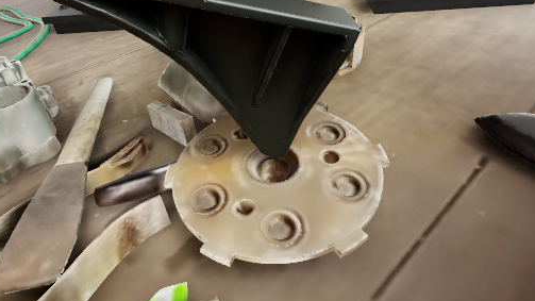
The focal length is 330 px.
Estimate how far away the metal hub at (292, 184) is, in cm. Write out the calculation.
Physical size ≈ 10.2 cm
Edges: (172, 193), (382, 178)
Size in pixels = √((382 - 172)² + (193 - 178)²) = 211 px
Distance from the camera = focal length × physical size / size in pixels = 330 × 10.2 / 211 = 16.0 cm
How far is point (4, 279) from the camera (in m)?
0.15
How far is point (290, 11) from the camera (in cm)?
10.9
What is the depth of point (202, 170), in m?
0.18
